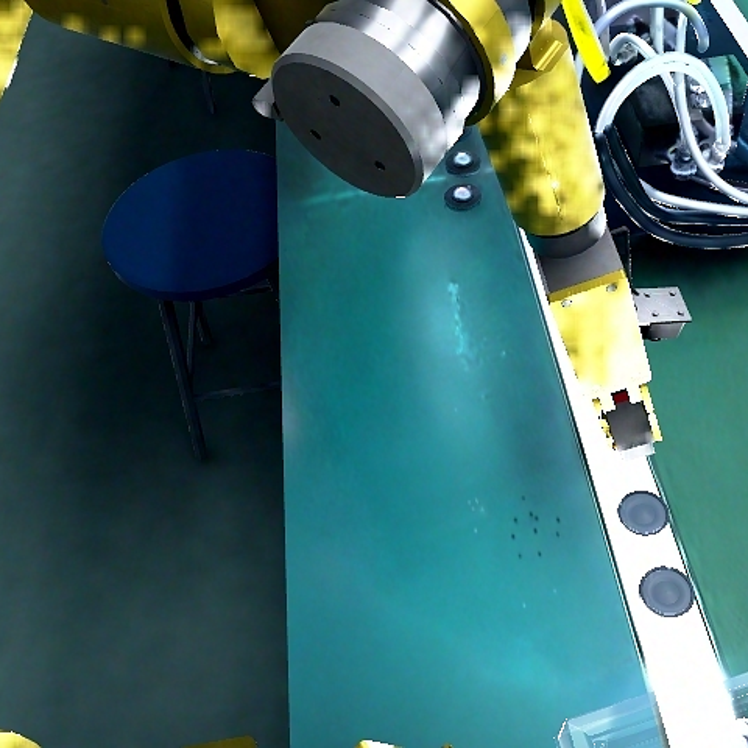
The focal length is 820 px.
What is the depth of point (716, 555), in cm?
56.3
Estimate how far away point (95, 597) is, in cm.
136.9
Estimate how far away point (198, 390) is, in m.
1.62
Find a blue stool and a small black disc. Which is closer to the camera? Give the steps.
Blue stool: pixel (169, 234), depth ≈ 122.7 cm
Small black disc: pixel (462, 161), depth ≈ 81.1 cm
Depths: 81.1 < 122.7
Answer: small black disc
